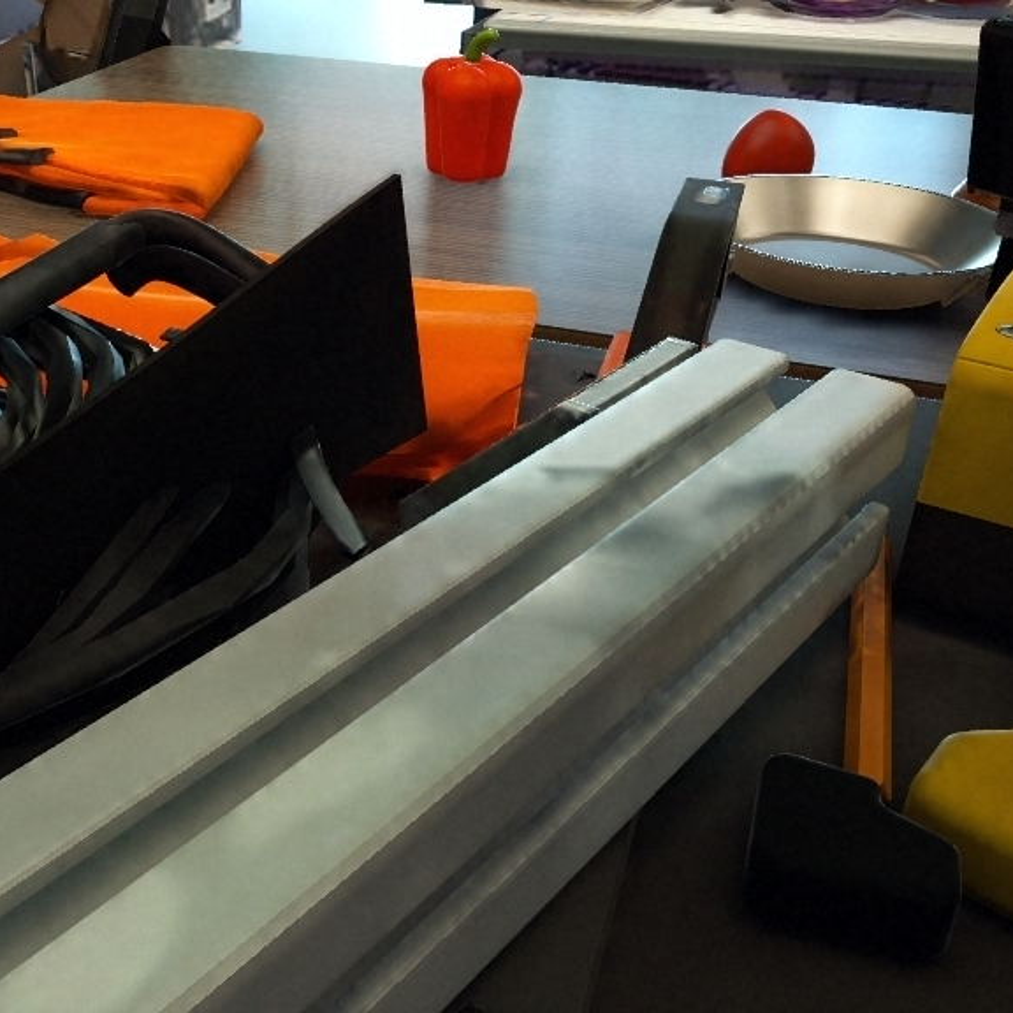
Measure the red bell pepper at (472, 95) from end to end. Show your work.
Real span: about 6.7 cm
Edges: (470, 42), (476, 181)
Span in pixels = sqrt((476 - 470)^2 + (181 - 42)^2) = 139 px
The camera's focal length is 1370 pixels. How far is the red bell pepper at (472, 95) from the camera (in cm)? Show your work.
Distance from the camera = focal length * real span / span in pixels = 1370 * 6.7 / 139 = 66.0 cm
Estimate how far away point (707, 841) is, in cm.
21.7
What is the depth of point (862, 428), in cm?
23.0
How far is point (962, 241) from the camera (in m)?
0.585
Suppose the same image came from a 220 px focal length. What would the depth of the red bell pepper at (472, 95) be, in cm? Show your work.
Distance from the camera = focal length * real span / span in pixels = 220 * 6.7 / 139 = 10.6 cm
